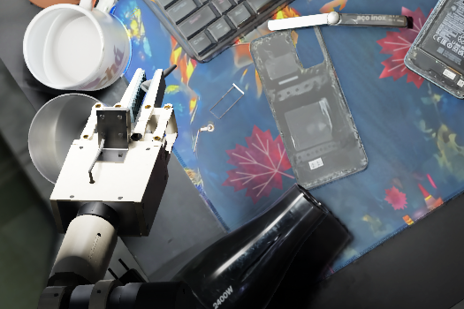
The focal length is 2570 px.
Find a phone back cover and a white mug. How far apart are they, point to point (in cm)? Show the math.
Phone back cover: pixel (317, 94), depth: about 254.4 cm
White mug: pixel (69, 47), depth: about 260.2 cm
Offset across the image: about 25.1 cm
Depth offset = 260.2 - 254.4 = 5.8 cm
Straight-line distance = sqrt(offset across the image^2 + depth offset^2) = sqrt(25.1^2 + 5.8^2) = 25.8 cm
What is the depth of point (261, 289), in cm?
248.9
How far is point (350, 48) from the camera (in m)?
2.54
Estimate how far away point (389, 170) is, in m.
2.53
